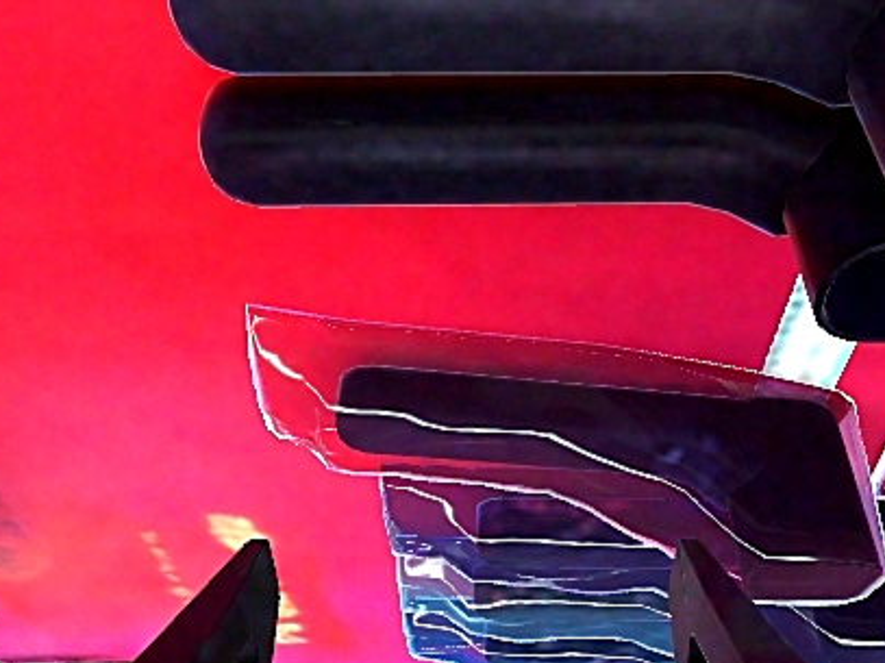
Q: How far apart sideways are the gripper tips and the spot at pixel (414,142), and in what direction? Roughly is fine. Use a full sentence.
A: The off-center distance of the spot at pixel (414,142) from the gripper centerline is 0.01 m left.
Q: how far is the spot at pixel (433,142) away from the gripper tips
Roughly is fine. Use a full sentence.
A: Measured at the fingertips, my distance to the spot at pixel (433,142) is 0.07 m.
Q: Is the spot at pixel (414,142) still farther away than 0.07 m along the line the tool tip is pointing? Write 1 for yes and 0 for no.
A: 0
